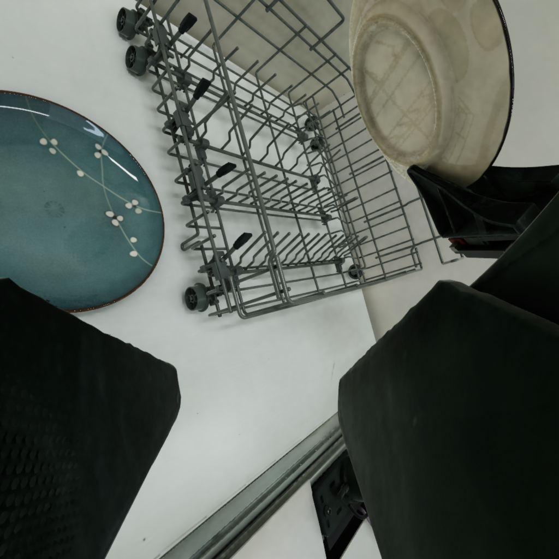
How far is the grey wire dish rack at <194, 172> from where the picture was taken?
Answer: 37 centimetres
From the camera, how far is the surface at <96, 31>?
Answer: 42 centimetres
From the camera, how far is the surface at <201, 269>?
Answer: 38 centimetres
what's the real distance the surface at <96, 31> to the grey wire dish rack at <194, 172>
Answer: 24 centimetres
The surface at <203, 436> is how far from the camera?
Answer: 39 centimetres
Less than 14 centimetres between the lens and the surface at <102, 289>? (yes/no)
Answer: no
